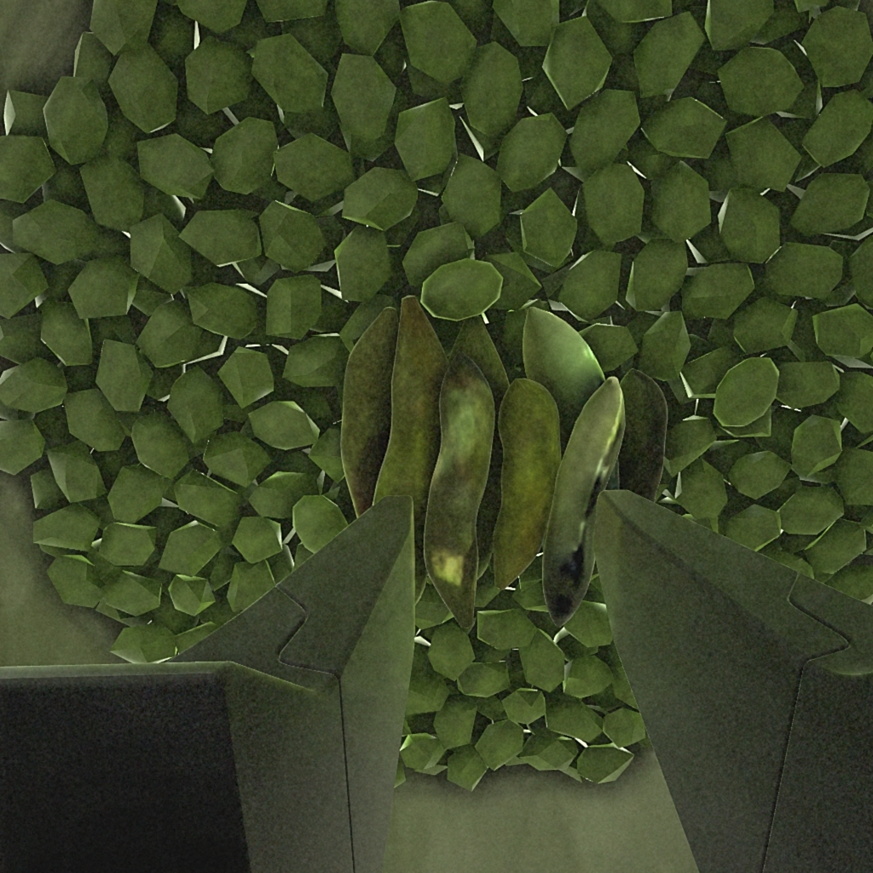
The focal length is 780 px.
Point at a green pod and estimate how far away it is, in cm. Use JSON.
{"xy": [458, 568], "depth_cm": 12.6}
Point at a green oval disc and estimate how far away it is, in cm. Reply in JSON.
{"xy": [471, 282], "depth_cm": 12.3}
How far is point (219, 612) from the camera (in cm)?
16.3
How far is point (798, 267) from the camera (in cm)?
13.1
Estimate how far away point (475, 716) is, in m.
0.17
